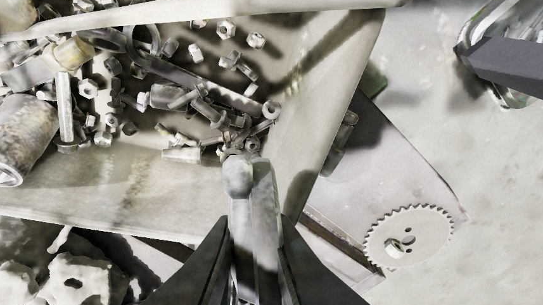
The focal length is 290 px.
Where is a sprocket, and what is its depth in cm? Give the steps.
Position in the image: (433, 231)
Edge pixels: (364, 253), (449, 221)
Apparent span = sqrt((449 - 364)^2 + (253 - 221)^2) = 91 px
True span: about 6.8 cm
Depth = focal length * true span / apparent span = 290 * 6.8 / 91 = 21.7 cm
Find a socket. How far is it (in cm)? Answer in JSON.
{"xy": [37, 125], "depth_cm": 12.9}
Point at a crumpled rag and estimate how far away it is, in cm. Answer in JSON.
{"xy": [23, 249], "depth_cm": 16.9}
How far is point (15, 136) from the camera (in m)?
0.12
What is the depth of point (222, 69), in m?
0.15
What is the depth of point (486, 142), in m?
0.57
